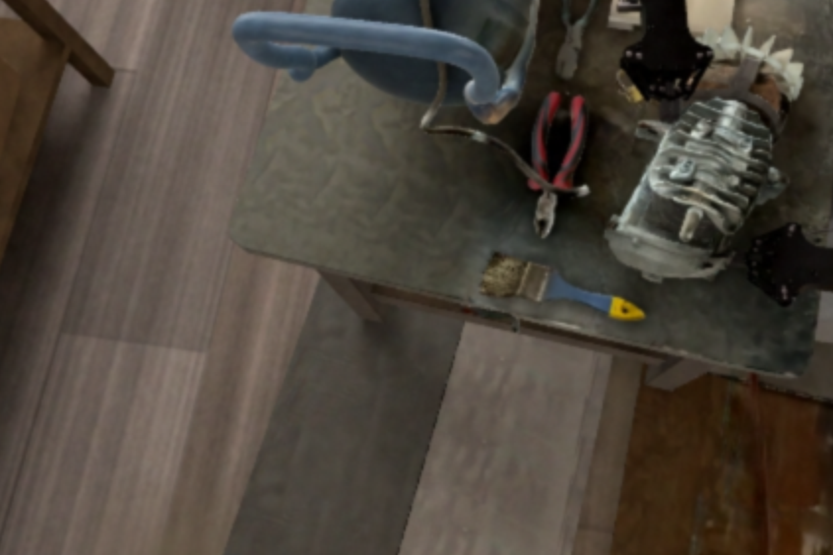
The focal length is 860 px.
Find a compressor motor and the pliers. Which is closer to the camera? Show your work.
Compressor motor: at (692, 211), depth ≈ 79.4 cm
Pliers: at (568, 69), depth ≈ 110.0 cm
Depths: 79.4 < 110.0
Closer to the camera: compressor motor
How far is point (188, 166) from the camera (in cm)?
181.1
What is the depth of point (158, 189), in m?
1.795
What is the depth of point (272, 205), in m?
1.053
